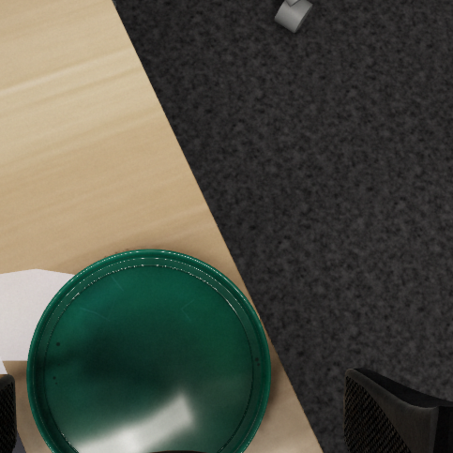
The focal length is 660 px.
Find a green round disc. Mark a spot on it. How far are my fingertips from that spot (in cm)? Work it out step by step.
Where the fingertips would meet: at (179, 407), depth ~ 20.3 cm
Green round disc: at (163, 360), depth ~ 24.3 cm
Ahead = object depth - fingertip depth = 24.3 - 20.3 = 4.0 cm
Right of the fingertips ~ -0.6 cm
Down from the fingertips ~ -0.6 cm
Total distance = sqrt(ahead**2 + right**2 + down**2) = sqrt(4.0**2 + (-0.6)**2 + (-0.6)**2) = 4.1 cm
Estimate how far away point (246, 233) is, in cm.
101.0
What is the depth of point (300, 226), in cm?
102.1
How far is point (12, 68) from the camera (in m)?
0.271
